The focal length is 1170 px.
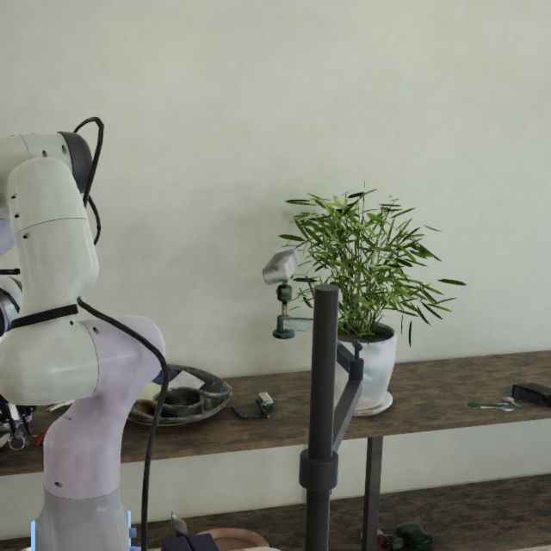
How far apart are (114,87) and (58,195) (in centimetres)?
77.9

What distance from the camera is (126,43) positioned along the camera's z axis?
2380mm

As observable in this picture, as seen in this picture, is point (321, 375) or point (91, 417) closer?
point (321, 375)

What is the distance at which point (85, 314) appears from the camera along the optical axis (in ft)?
8.22

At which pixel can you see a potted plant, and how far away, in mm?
(384,356), 2412 mm

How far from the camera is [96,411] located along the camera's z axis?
1.67 m

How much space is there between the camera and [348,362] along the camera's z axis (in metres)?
1.93

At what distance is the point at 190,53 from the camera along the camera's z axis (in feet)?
7.96

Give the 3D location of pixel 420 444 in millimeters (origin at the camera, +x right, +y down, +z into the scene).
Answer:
(355, 413, 2859)

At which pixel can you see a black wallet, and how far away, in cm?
(526, 391), 253.8 cm

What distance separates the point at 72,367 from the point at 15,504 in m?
1.08

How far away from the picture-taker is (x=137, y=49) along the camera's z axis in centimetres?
238.9

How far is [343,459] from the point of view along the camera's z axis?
2802 mm

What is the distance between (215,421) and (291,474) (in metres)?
0.45

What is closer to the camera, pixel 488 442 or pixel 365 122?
pixel 365 122

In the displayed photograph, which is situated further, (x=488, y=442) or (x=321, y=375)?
(x=488, y=442)

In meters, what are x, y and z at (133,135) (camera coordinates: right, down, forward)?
(-0.295, -0.291, 2.434)

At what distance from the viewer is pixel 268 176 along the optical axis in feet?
8.37

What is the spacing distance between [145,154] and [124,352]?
0.88 meters
